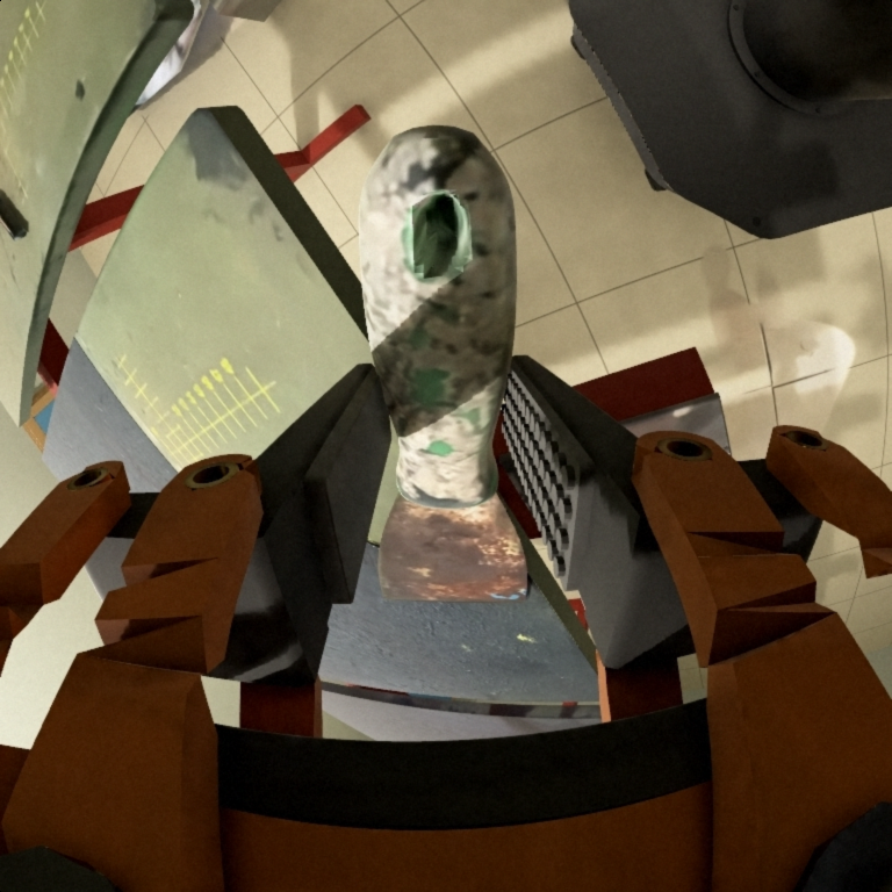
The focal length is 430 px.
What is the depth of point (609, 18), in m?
0.299
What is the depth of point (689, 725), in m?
0.018
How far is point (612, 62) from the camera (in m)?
0.336
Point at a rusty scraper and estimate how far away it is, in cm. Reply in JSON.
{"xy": [430, 344], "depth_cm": 8.4}
